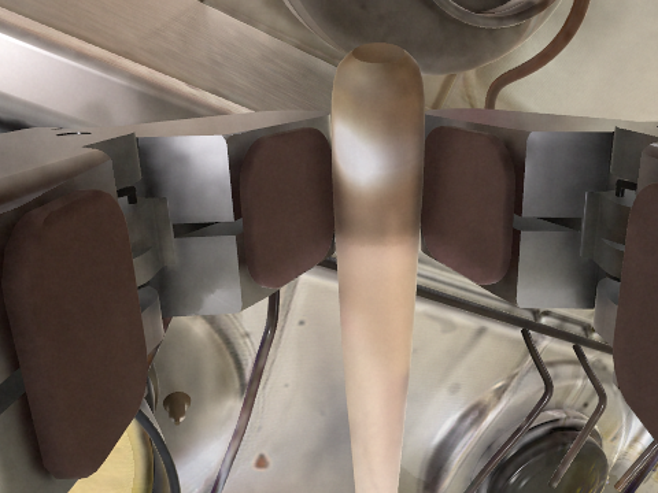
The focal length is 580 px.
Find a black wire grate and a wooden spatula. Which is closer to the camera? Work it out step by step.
Black wire grate: pixel (551, 330), depth ≈ 27.0 cm
Wooden spatula: pixel (379, 189), depth ≈ 11.8 cm
Compare the depths: 11.8 < 27.0
Closer to the camera: wooden spatula
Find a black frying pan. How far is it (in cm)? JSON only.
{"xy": [162, 475], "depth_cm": 17.2}
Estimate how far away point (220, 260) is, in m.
0.105
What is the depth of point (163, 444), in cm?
15.3
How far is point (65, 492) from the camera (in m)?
0.062
